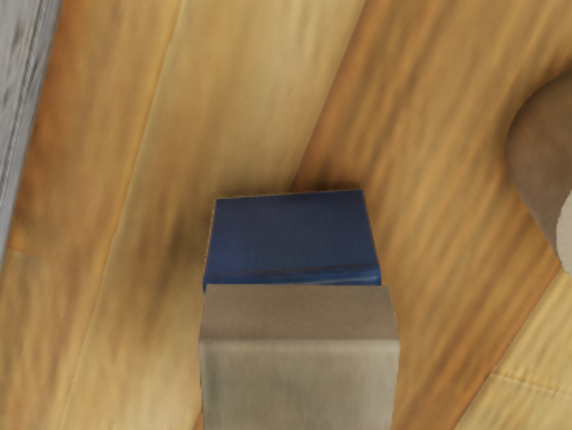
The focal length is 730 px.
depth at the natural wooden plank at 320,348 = 10.4 cm
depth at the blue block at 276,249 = 12.3 cm
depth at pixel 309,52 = 12.9 cm
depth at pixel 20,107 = 11.9 cm
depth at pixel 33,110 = 13.0 cm
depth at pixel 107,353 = 16.2 cm
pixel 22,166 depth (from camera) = 13.8 cm
